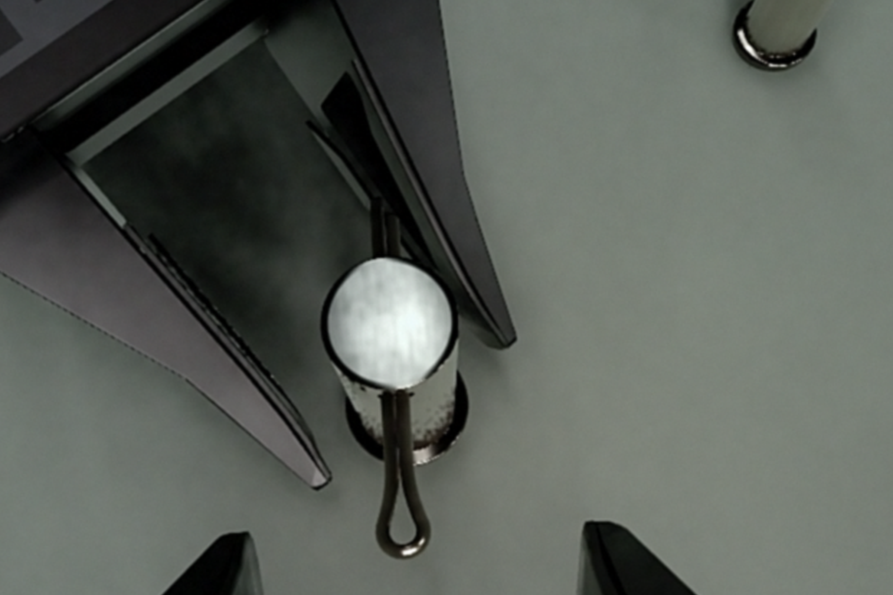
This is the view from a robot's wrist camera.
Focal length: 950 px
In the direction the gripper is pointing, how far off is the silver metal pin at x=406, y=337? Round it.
The silver metal pin at x=406, y=337 is 4 centimetres ahead.
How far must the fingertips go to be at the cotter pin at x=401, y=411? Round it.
About 4 centimetres.
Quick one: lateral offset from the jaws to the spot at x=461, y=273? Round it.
1 centimetre right to line up with the spot at x=461, y=273.
